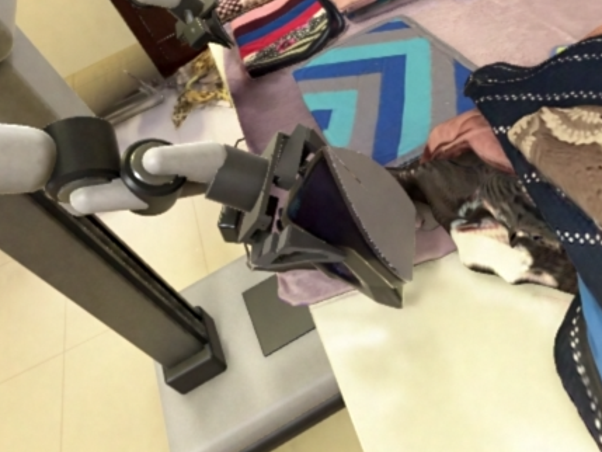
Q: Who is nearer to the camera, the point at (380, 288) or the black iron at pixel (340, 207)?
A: black iron at pixel (340, 207)
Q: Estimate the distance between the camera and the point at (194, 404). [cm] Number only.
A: 132.2
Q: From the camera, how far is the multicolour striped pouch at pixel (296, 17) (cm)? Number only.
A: 111.9
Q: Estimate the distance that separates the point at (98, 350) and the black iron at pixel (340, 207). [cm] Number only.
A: 152.0
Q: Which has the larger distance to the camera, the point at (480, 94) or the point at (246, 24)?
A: point at (246, 24)
